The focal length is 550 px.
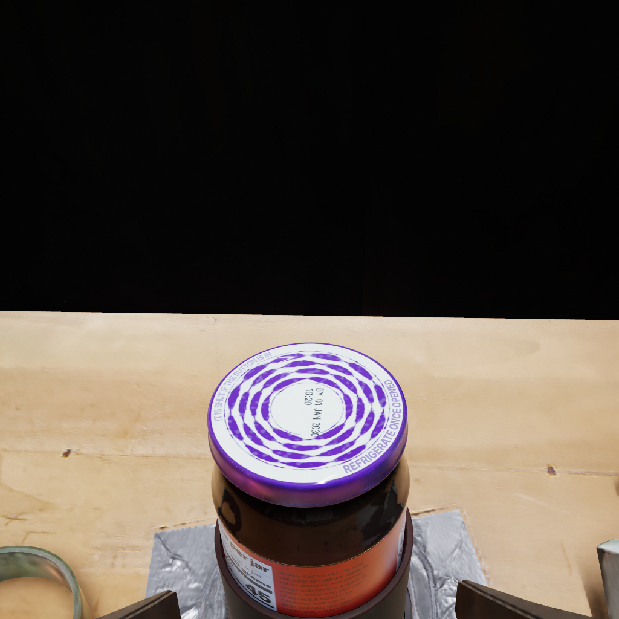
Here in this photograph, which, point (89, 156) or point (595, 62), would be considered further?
point (89, 156)

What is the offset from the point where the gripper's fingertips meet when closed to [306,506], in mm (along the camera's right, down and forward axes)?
(-3, -20, 13)

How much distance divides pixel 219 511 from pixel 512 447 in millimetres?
214

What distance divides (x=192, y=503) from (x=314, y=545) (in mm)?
160

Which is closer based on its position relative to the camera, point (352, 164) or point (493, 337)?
point (493, 337)

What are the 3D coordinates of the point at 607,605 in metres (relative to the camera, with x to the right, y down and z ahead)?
(0.128, 0.127, 0.236)

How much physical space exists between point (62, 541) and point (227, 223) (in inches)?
17.92

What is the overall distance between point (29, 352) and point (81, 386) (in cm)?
6.6

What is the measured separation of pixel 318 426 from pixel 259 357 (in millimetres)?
39

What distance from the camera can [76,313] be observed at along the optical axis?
1.530ft

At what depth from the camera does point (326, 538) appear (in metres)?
0.170

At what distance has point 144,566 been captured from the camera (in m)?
0.281

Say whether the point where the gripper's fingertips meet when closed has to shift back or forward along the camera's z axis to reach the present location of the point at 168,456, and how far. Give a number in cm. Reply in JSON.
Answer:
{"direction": "forward", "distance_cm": 19.2}

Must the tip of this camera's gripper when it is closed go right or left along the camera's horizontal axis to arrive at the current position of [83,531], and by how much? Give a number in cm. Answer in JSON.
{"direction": "left", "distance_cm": 12.5}

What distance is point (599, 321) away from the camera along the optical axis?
1.421ft

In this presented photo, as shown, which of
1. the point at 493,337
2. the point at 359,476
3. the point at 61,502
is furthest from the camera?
the point at 493,337

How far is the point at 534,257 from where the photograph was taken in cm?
70.0

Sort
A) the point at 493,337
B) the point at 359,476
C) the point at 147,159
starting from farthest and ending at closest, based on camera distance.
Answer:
1. the point at 147,159
2. the point at 493,337
3. the point at 359,476

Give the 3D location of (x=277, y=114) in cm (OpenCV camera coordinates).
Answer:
(-3.4, -20.8, 58.8)

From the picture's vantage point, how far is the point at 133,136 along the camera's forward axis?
2.099 ft

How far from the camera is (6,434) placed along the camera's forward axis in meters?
0.357

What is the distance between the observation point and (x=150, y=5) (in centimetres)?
55.7

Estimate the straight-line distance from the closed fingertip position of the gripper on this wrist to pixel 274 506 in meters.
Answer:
0.031

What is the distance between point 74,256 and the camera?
746 mm

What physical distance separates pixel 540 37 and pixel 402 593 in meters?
0.557

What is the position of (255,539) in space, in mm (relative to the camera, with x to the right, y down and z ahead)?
(-17, 73, 175)
